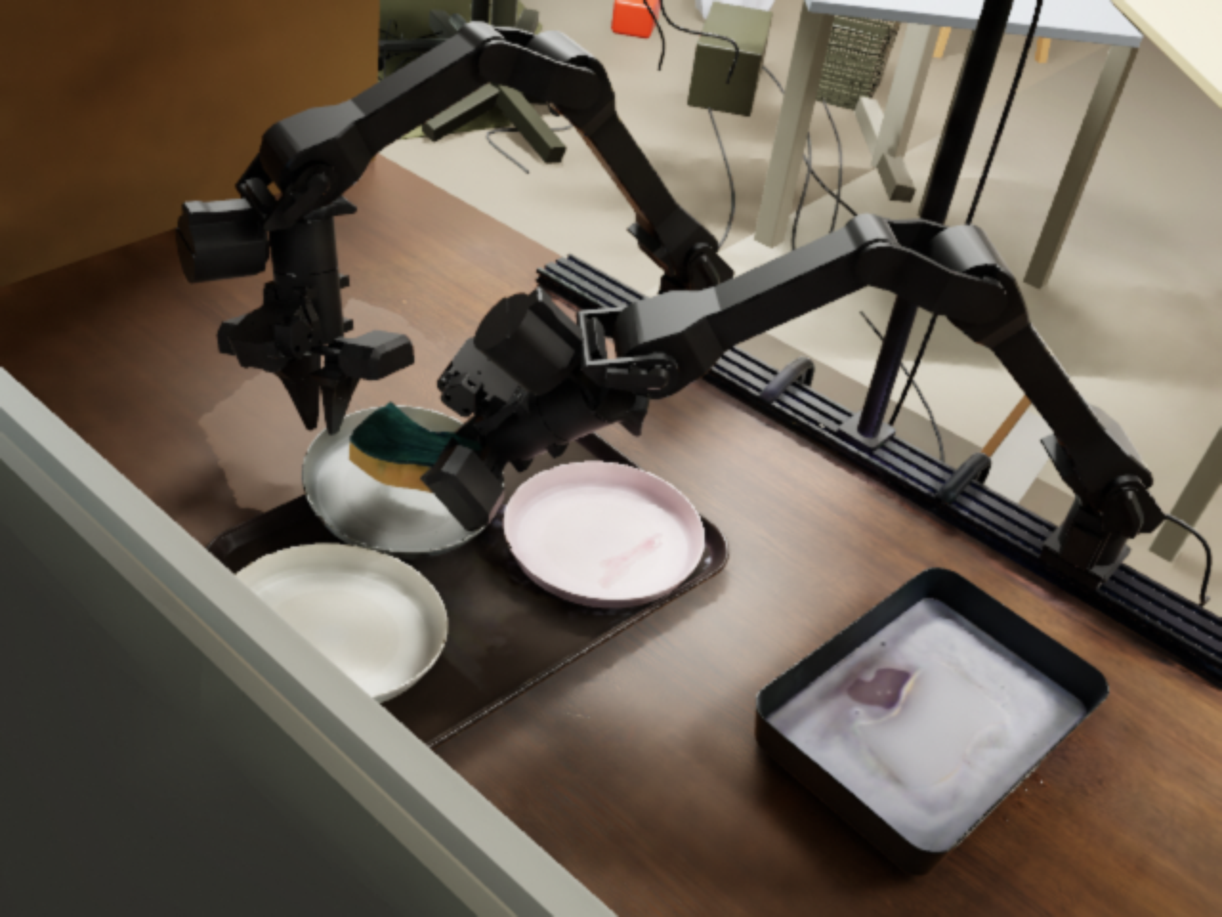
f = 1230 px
Kindly provide the distance between the light pink plate located at (585,509) and the black rectangular tray located at (959,688). (in inches) Tell me briefly.
About 14.7in, straight-line.

the black rectangular tray located at (959,688), width
(in inches) Tell me briefly.
I'd put it at 7.1in.

